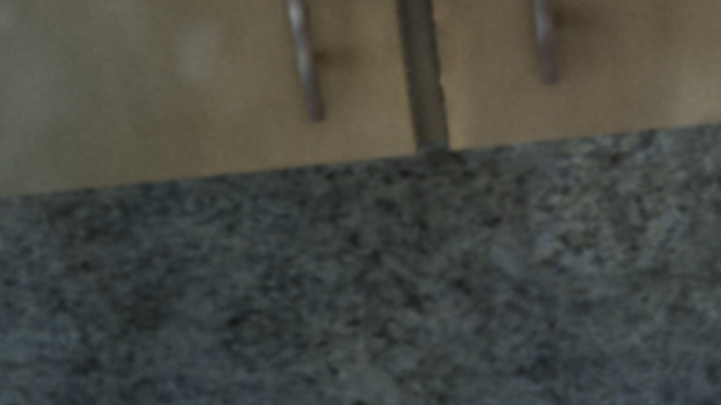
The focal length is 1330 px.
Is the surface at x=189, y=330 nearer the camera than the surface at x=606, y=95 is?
Nope
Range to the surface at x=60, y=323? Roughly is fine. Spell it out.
One hundred thirty-four centimetres
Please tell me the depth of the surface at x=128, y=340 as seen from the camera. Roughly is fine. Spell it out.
One hundred thirty-five centimetres
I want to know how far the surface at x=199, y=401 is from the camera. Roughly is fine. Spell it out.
One hundred thirty-eight centimetres
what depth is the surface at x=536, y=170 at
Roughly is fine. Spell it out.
One hundred twenty-three centimetres
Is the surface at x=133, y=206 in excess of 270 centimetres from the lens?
Nope
